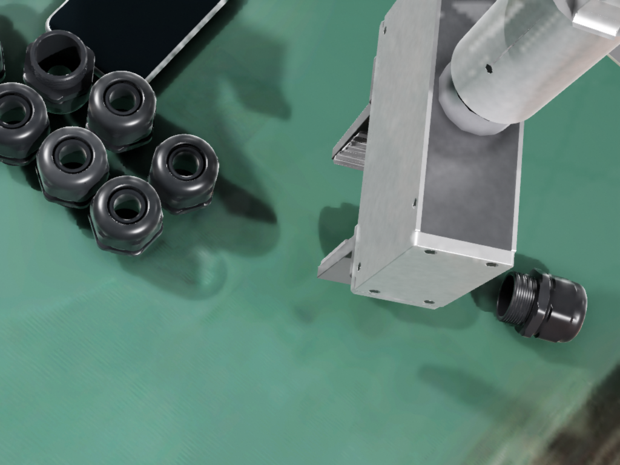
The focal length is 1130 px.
> What's the camera depth reading for the gland at (42,56)? Use inches. A rough figure will do.
27
> What's the camera depth reading for the point at (174,114)? Use inches. A rough figure will do.
28
> What's the camera depth reading for the point at (266,222)? Use inches. A rough figure will do.
28
> What's the camera depth reading for the point at (254,299)? Use inches. A rough figure will do.
27
> What's the camera depth reading for the point at (459,252)? Use inches. A rough figure will do.
18
> What's the camera depth reading for the point at (287,330)? Use inches. A rough figure will do.
27
> Determine the distance from the point at (174,114) to the gland at (42,56). Use inches. A rough figure will do.
3
> Along the viewing direction, how far away is the point at (373,360)? Use inches. A rough figure will do.
27
